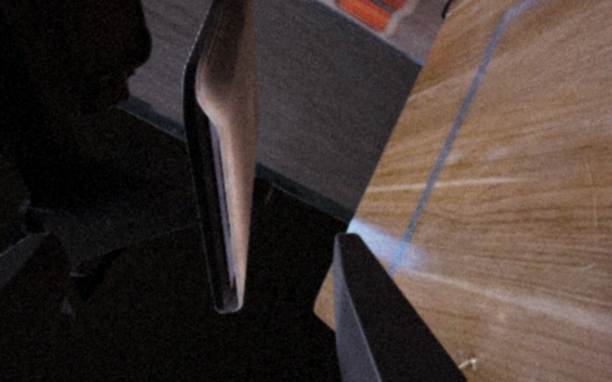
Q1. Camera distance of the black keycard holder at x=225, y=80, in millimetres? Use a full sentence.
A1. The camera is separated from the black keycard holder at x=225, y=80 by 88 millimetres.

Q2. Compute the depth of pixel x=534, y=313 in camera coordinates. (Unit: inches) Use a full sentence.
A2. Seen from the camera, pixel x=534, y=313 lies at a depth of 12.9 inches.

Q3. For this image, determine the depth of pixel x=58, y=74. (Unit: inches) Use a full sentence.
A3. From the viewpoint of this photo, pixel x=58, y=74 is 6.5 inches away.

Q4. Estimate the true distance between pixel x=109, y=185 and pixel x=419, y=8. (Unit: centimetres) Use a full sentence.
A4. distance from pixel x=109, y=185 to pixel x=419, y=8 is roughly 94.1 centimetres

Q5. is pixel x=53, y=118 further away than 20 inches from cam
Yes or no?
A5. No.

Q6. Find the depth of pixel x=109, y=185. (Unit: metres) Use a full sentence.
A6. Pixel x=109, y=185 sits 0.165 metres from the camera.

